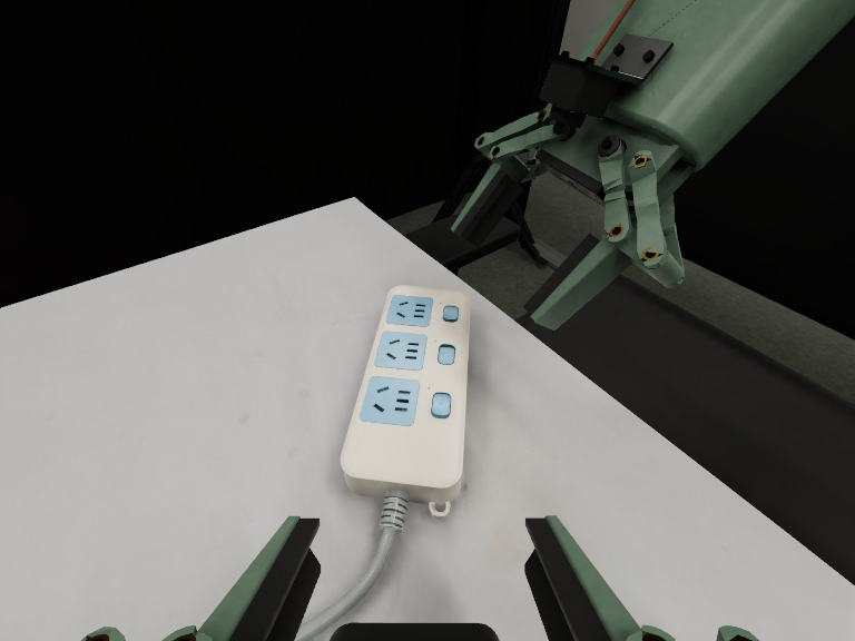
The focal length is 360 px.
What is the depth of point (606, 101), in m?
0.166
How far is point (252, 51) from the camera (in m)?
1.031
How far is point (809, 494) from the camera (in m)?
0.413
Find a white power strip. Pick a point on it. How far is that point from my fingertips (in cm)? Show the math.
Where the fingertips would meet: pixel (423, 521), depth ~ 15.1 cm
White power strip: pixel (412, 344), depth ~ 26.7 cm
Forward = object depth - fingertip depth = 26.7 - 15.1 = 11.6 cm
Right of the fingertips ~ -0.9 cm
Down from the fingertips ~ -6.6 cm
Total distance = sqrt(forward**2 + right**2 + down**2) = sqrt(11.6**2 + (-0.9)**2 + (-6.6)**2) = 13.4 cm
